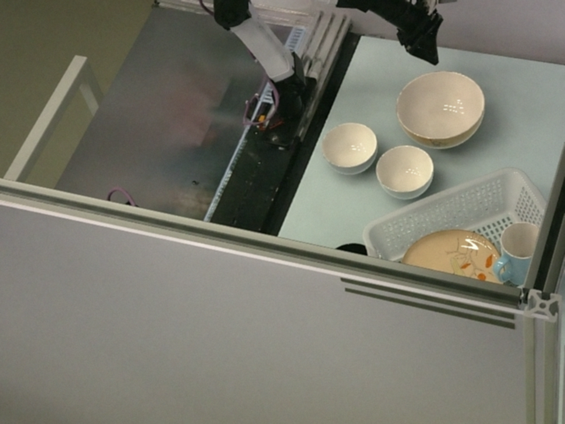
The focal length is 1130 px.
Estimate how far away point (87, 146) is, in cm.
261.2
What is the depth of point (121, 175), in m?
2.54
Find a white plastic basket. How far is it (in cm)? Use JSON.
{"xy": [375, 244], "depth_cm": 222.4}
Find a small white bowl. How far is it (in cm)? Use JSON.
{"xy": [411, 174], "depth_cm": 238.4}
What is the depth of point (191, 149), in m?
2.55
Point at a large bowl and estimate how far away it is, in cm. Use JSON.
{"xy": [435, 101], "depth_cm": 246.7}
